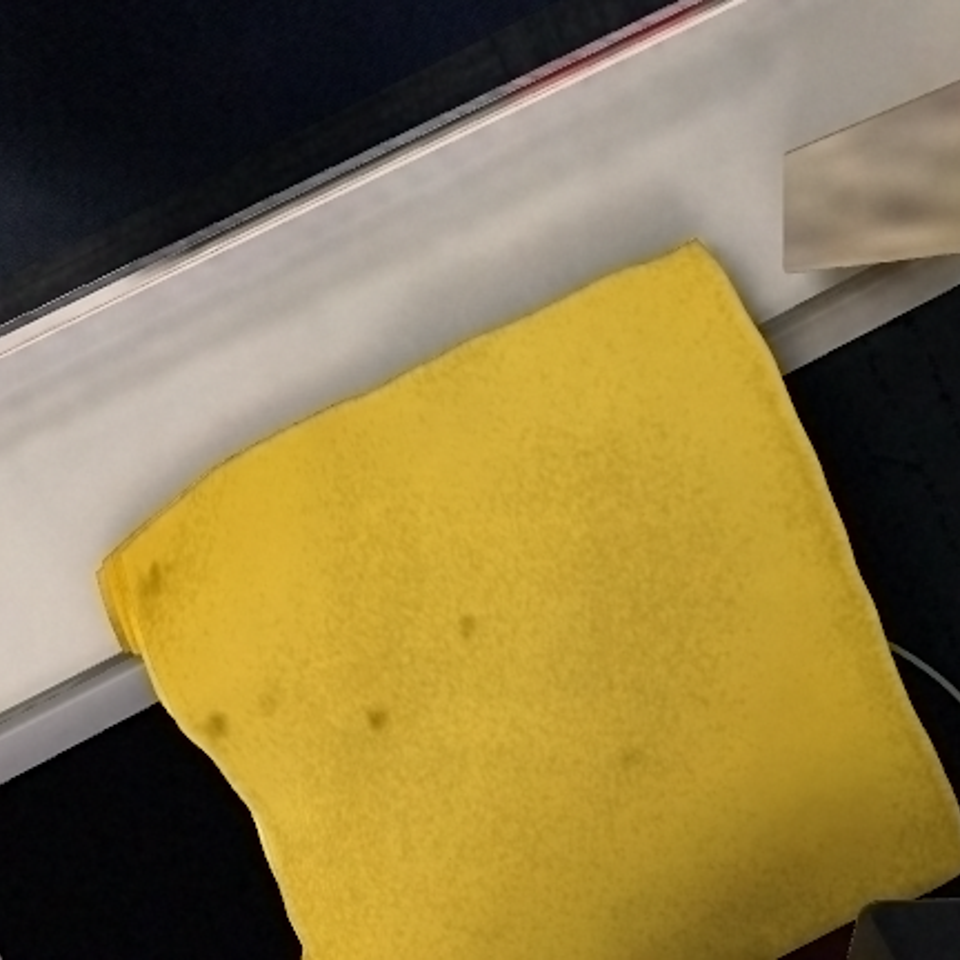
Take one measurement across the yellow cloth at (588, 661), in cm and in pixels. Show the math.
True size ≈ 9.5 cm
Edges: (249, 810), (850, 547)
Size in pixels = √((850 − 249)² + (810 − 547)²) = 656 px
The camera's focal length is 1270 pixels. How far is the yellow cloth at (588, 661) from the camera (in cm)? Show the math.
Depth = focal length × true size ÷ size in pixels = 1270 × 9.5 ÷ 656 = 18.4 cm
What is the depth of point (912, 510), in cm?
19.5
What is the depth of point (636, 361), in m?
0.180
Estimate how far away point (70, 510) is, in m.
0.183
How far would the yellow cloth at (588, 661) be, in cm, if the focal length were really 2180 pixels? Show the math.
Depth = focal length × true size ÷ size in pixels = 2180 × 9.5 ÷ 656 = 31.6 cm
